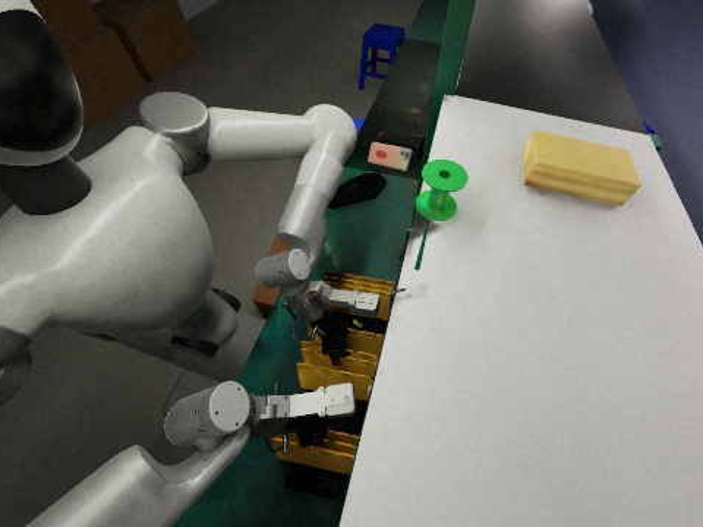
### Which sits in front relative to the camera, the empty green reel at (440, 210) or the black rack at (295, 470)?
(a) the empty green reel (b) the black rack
(a)

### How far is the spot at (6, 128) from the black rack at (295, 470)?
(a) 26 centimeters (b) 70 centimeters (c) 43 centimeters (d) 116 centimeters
(b)

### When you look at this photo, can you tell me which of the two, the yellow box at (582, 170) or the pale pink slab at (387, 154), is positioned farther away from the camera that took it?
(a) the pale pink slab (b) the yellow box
(a)

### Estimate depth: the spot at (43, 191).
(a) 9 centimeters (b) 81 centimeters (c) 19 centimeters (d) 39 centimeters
(d)

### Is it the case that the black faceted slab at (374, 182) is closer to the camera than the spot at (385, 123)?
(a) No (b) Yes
(b)

